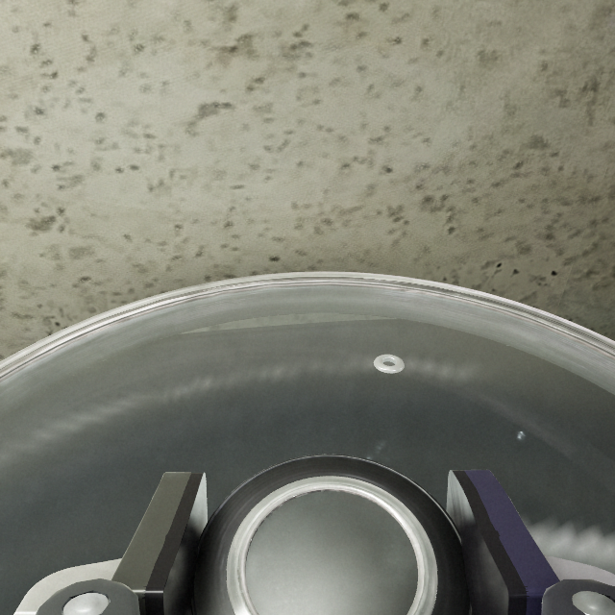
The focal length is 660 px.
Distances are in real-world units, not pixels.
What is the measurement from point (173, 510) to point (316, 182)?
154mm

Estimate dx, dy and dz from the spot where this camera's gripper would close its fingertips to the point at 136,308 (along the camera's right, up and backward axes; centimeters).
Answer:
(-6.1, 3.8, -9.5)

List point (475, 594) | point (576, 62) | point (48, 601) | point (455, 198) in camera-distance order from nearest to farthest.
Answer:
point (48, 601) < point (475, 594) < point (576, 62) < point (455, 198)

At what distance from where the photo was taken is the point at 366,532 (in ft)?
0.36

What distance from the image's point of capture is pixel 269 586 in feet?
0.34

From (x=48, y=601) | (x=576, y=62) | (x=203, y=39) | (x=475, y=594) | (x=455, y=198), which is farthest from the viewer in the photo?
(x=455, y=198)

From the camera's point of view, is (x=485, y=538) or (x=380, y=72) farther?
(x=380, y=72)

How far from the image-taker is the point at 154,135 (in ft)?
0.71

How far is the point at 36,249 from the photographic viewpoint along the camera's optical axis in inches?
9.36

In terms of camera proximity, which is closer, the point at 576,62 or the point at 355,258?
the point at 576,62

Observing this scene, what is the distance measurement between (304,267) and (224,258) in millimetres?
31

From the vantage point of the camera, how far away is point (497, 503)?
0.11m

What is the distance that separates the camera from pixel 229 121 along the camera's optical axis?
21.8 cm

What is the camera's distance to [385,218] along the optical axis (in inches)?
9.81

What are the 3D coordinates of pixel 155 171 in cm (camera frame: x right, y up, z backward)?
(-5.2, 4.6, -22.5)

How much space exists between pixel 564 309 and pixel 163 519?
0.771 ft

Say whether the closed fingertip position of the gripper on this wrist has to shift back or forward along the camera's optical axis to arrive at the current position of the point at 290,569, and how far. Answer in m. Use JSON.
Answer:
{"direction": "back", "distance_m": 0.019}

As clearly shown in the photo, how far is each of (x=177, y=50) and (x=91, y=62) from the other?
2.6 centimetres

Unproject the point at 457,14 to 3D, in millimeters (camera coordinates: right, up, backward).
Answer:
(47, 91, -206)

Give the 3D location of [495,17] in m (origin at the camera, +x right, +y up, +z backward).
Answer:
(0.059, 0.091, -0.208)

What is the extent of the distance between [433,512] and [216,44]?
6.04 inches

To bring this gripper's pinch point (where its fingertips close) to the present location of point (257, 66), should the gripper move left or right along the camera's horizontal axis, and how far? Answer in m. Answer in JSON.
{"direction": "left", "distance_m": 0.020}

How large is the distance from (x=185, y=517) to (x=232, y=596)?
0.046ft

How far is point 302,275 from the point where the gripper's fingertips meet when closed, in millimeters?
120

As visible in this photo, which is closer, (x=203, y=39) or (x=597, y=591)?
(x=597, y=591)

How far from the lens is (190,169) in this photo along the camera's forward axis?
0.23 metres

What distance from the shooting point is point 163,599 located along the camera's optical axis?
0.08 m
